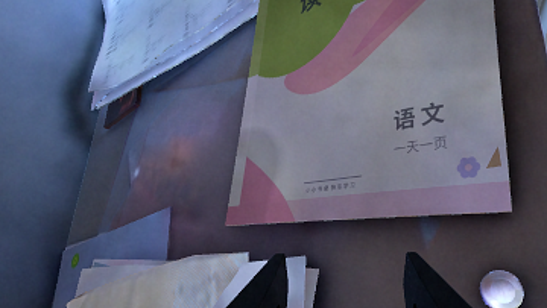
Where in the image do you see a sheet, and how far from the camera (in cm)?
(313, 278), 22.5 cm

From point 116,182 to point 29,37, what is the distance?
236 millimetres

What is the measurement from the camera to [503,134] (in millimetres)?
170

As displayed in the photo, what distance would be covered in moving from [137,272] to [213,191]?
9.7 cm

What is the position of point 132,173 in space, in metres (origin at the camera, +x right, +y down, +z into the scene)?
(-0.158, 0.026, 0.459)

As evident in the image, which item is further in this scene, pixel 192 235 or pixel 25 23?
pixel 25 23

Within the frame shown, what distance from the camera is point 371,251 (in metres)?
0.21

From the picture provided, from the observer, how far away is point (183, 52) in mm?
445

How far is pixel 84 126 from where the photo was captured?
0.57 m

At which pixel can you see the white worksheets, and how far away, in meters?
(225, 28), 0.408 meters

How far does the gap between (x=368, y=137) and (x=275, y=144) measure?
0.272 ft

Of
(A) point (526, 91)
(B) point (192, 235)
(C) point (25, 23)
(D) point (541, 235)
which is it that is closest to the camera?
(D) point (541, 235)

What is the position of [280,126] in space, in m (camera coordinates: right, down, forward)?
(0.008, -0.020, 0.285)

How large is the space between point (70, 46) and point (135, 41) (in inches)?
5.00

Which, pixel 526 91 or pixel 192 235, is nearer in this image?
pixel 526 91

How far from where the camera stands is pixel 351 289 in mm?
216

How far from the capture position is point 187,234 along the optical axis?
35.0 cm

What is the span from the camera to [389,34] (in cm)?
23.6

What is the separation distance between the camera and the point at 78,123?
568 millimetres
